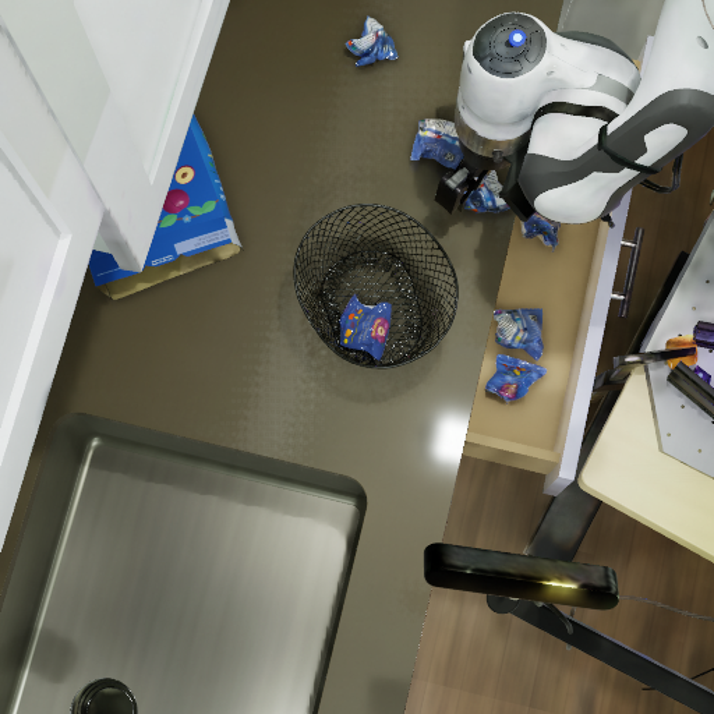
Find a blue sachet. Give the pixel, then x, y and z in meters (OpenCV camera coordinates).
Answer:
(512, 378), at (0.204, 0.028, 1.665)

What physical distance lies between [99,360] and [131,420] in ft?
0.276

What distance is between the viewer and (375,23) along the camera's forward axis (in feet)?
5.236

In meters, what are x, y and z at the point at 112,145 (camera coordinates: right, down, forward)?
(-0.175, -0.151, 0.908)

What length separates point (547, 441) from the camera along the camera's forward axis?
166.7cm

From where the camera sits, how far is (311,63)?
1614 millimetres

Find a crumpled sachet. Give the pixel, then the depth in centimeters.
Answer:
(371, 35), 159.1 centimeters

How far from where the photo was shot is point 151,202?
41.63 inches

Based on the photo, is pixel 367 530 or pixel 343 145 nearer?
pixel 367 530

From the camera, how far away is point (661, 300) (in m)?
2.425

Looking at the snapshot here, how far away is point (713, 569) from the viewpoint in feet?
7.823

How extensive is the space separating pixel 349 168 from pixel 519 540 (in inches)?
41.46

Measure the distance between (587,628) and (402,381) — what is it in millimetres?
416

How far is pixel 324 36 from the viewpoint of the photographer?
1.622m

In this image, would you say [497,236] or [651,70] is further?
[497,236]

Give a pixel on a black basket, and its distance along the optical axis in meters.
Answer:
(327, 296), 1.538 meters

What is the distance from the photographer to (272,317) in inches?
60.48

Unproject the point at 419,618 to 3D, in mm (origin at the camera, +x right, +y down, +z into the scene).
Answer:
(71, 299, 1452)

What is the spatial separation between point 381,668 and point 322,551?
24.8 centimetres

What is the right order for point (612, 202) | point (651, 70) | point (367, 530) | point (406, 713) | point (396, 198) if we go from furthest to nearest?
point (406, 713) → point (396, 198) → point (367, 530) → point (612, 202) → point (651, 70)
